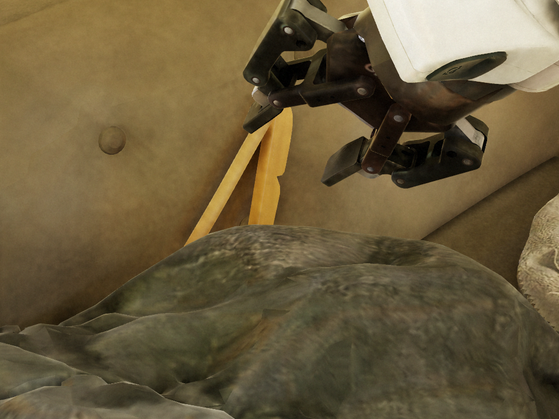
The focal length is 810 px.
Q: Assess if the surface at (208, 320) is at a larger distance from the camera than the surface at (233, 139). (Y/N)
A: N
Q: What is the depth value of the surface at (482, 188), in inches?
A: 31.1
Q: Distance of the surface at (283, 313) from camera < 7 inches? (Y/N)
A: N
